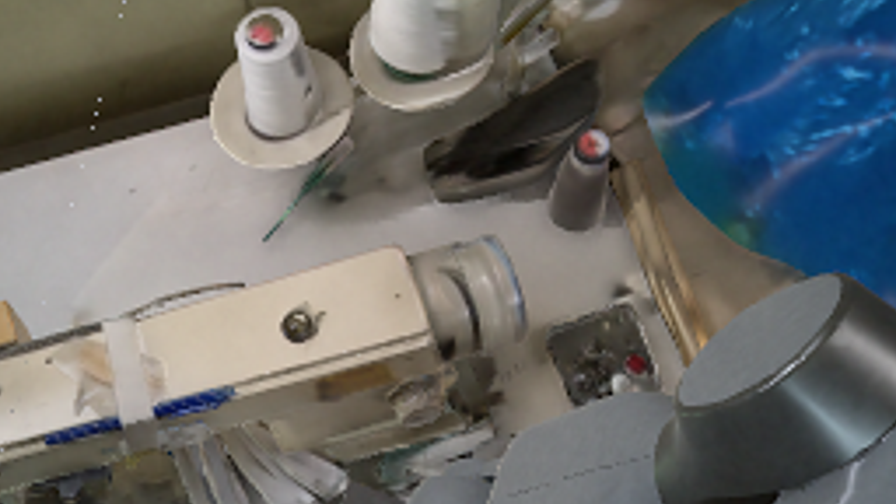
<question>What does the thin thread cone seen at <267, 68> measure across? Roughly is fine.</question>
<answer>6 cm.</answer>
<question>Report the longest visible dimension of the thin thread cone seen at <267, 68>. Roughly is fine.</question>
<answer>12 cm.</answer>
